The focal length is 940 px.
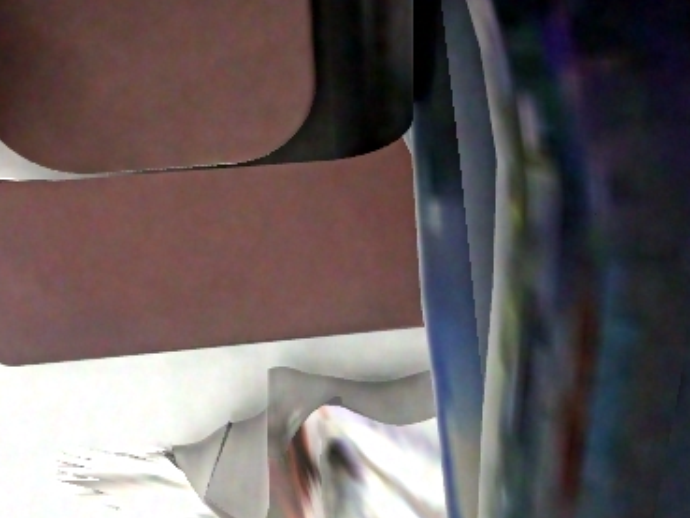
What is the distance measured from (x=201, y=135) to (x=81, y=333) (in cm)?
18.3

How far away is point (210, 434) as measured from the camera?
0.292 metres

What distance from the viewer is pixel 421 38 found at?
0.344 ft

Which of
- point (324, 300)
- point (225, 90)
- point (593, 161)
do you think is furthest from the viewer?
point (324, 300)

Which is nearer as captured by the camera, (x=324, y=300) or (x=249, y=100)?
(x=249, y=100)

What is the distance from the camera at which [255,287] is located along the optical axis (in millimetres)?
252

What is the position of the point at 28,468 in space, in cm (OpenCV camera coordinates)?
(-9.6, 6.3, 30.2)

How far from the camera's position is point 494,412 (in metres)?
0.091

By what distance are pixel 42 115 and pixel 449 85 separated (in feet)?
0.141

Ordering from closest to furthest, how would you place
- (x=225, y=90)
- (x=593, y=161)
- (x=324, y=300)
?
(x=593, y=161)
(x=225, y=90)
(x=324, y=300)

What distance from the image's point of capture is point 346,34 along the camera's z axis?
0.296 feet

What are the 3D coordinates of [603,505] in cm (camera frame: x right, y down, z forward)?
(2.3, 2.2, 8.3)

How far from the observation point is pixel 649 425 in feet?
0.251

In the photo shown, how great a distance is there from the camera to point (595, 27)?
6.1cm

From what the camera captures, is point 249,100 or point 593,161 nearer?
point 593,161

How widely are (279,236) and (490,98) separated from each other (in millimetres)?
169

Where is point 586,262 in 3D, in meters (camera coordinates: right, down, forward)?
(0.019, 0.000, 0.071)

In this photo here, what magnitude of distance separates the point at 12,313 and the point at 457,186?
184 mm

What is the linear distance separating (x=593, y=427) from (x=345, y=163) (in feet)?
0.513

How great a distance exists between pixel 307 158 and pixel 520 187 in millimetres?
29

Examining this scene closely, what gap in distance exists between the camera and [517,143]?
73 millimetres

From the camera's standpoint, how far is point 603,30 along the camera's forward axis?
2.41 inches

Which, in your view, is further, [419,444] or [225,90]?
[419,444]
